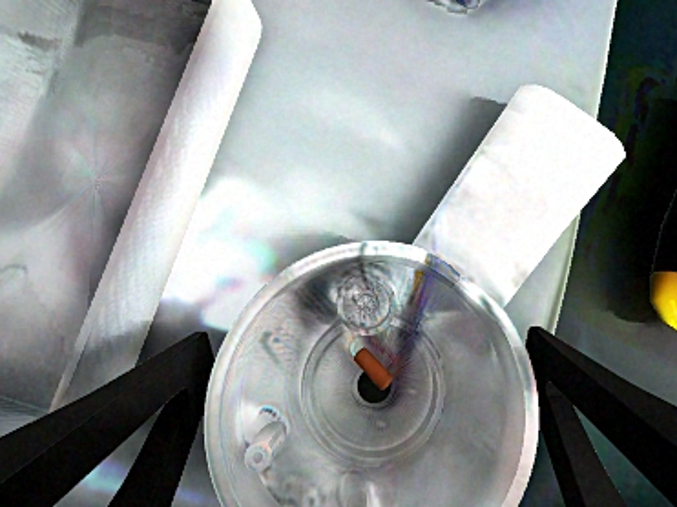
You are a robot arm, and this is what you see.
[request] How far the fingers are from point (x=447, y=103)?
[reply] 8.4 cm
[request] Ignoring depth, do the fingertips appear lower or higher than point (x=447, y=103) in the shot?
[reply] lower
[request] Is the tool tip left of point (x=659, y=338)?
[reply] yes
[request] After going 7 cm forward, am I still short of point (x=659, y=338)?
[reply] no
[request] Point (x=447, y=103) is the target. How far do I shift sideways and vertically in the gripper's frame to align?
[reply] right: 2.7 cm, up: 6.1 cm
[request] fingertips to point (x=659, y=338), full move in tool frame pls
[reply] right: 11.7 cm, down: 2.9 cm, forward: 3.1 cm
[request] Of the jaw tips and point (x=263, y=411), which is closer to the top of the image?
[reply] the jaw tips
